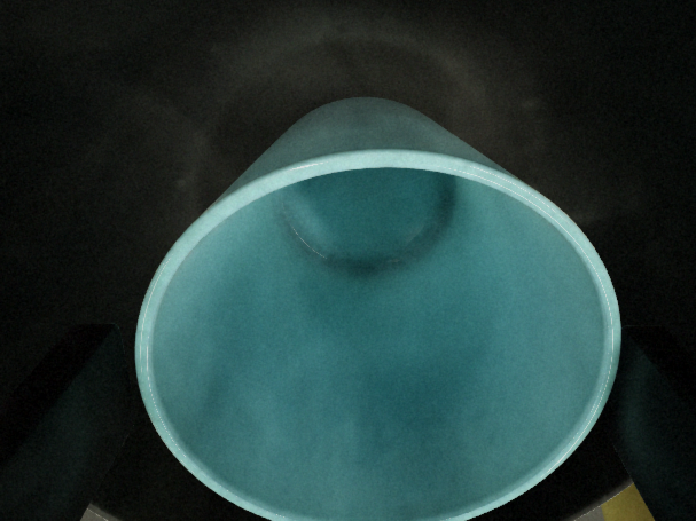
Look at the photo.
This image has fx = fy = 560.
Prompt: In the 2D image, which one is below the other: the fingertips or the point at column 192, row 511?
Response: In the 2D image, the point at column 192, row 511 is below the fingertips.

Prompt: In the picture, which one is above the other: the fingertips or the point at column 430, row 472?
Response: In the picture, the fingertips are above the point at column 430, row 472.

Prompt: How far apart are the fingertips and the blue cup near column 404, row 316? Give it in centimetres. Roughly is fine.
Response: 5 centimetres.

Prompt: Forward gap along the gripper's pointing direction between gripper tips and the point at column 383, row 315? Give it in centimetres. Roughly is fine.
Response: Close to 4 centimetres.

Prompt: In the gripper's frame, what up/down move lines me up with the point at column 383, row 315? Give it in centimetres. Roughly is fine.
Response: In the tool frame, the vertical correction needed to align with the point at column 383, row 315 is 2 centimetres down.

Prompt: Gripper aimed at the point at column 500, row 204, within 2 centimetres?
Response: No

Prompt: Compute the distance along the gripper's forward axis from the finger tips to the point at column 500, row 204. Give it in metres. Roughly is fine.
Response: Looks like 0.02 metres.

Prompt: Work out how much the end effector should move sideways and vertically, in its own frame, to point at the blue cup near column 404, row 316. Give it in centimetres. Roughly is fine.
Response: Shift 1 centimetre to the right and 2 centimetres down.

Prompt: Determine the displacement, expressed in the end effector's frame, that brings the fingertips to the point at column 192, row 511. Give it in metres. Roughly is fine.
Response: The fingertips will meet the point at column 192, row 511 after a gripper-frame move of 0.05 metres to the left, 0.07 metres down and 0.01 metres forward.

